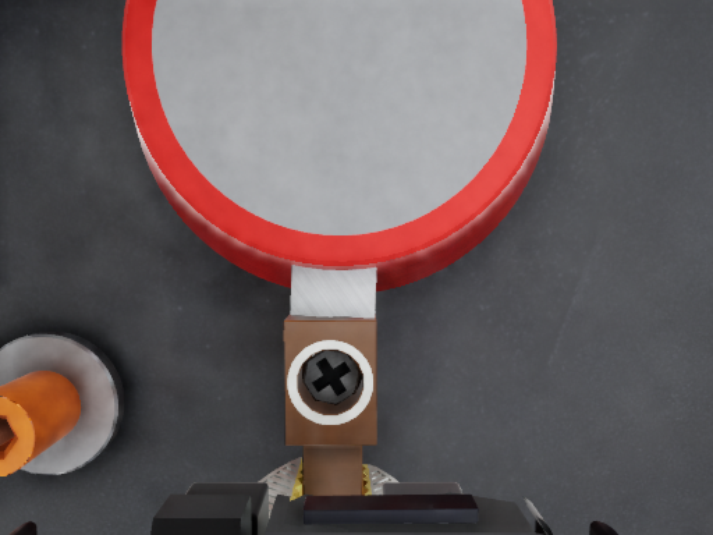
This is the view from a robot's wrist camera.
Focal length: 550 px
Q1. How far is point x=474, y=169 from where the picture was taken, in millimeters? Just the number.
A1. 149

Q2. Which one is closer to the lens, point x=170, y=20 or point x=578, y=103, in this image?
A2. point x=170, y=20

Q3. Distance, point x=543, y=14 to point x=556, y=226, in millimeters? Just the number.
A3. 94

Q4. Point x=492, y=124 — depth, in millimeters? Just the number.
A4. 149

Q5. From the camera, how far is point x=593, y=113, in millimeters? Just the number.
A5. 218

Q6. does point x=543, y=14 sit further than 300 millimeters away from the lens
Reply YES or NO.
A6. NO

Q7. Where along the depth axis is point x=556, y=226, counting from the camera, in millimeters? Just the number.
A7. 221

